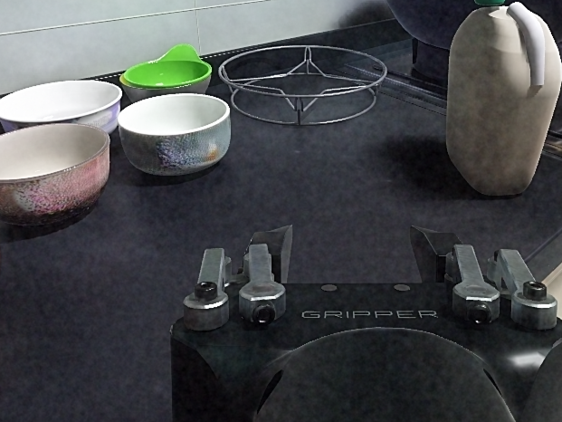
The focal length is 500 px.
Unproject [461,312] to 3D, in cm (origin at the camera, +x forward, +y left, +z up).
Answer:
(12.0, -4.4, -2.4)

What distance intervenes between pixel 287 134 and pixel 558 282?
0.369 m

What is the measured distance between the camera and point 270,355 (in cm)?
11.0

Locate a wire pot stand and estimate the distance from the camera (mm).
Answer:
[374, 83], 629 mm

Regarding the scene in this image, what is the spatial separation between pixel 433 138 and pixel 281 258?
467 millimetres

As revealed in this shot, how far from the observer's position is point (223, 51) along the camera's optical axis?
768 mm

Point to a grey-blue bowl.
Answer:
(164, 125)

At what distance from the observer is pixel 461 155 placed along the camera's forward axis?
0.497 metres

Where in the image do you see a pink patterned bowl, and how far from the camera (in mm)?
(73,157), 519 mm

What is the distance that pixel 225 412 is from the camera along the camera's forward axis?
11.1cm

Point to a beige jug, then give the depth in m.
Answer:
(506, 114), 0.414 m

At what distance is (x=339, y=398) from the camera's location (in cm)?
7.7

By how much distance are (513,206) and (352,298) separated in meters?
0.385

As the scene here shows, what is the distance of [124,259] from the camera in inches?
16.86

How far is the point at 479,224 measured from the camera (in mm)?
441

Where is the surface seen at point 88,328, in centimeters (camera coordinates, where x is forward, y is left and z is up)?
(36.9, 12.5, -7.4)

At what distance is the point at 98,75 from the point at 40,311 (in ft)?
1.274

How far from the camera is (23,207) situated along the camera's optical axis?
1.424ft
